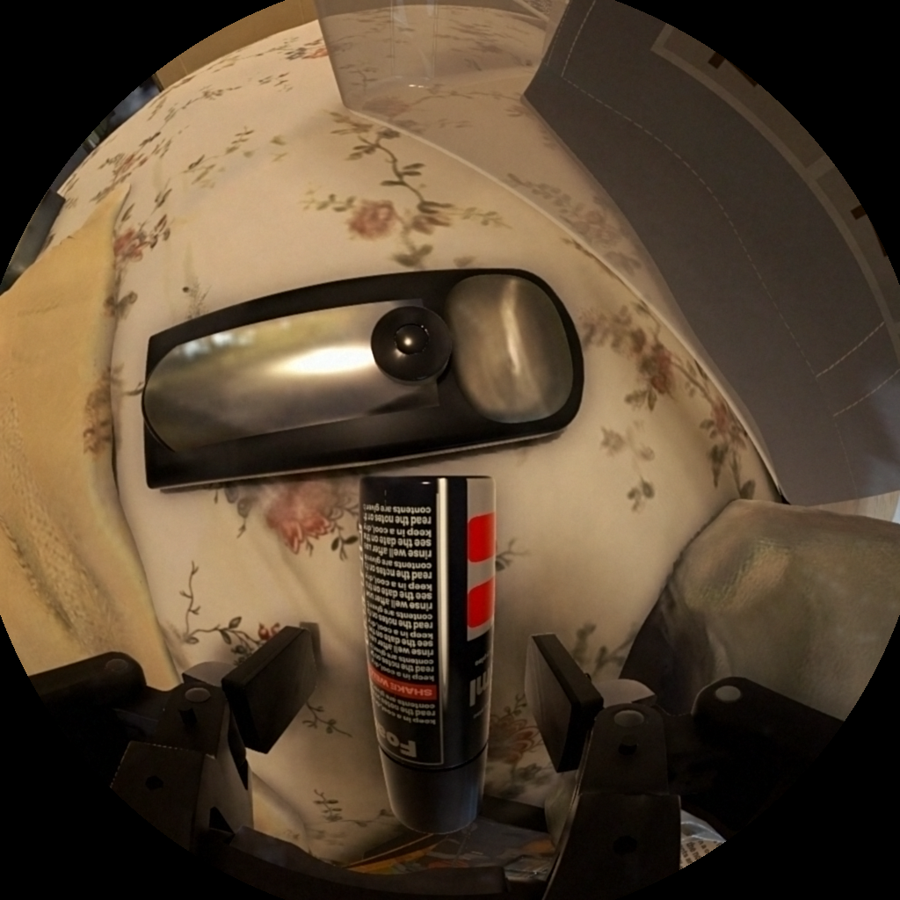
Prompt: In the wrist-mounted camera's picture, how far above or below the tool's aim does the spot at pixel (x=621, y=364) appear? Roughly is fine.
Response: Around 10 centimetres up, I think.

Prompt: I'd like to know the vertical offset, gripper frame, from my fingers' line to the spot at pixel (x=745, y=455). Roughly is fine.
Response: Just 6 centimetres up.

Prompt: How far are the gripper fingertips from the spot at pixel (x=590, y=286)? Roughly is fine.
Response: About 14 centimetres straight-line.

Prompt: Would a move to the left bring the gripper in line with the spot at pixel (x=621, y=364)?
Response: no

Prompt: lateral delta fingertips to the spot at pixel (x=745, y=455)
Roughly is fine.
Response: Roughly 17 centimetres to the right for the spot at pixel (x=745, y=455).

